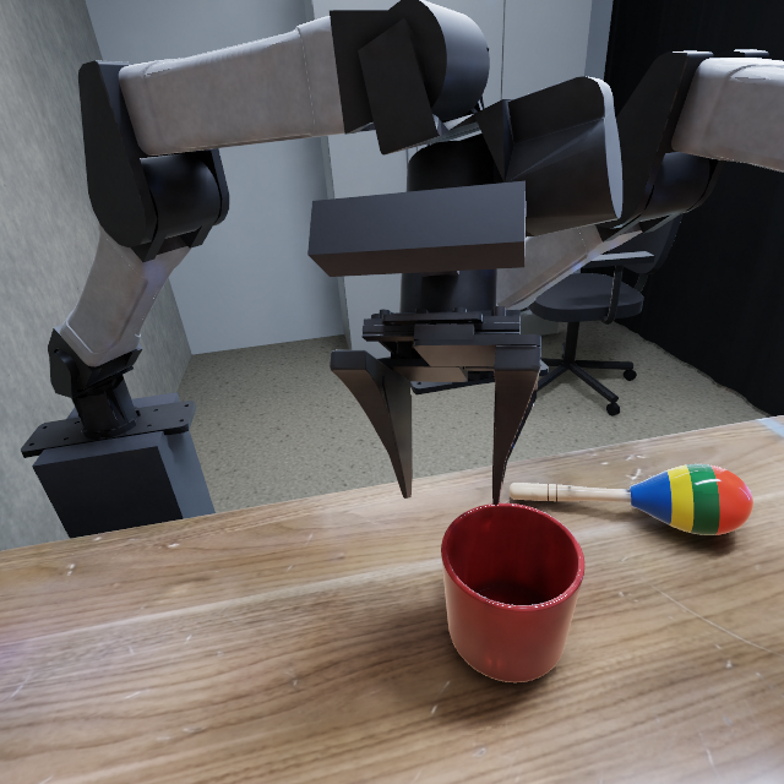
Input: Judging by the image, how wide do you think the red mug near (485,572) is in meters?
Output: 0.081 meters
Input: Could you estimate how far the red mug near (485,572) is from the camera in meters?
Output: 0.376 meters
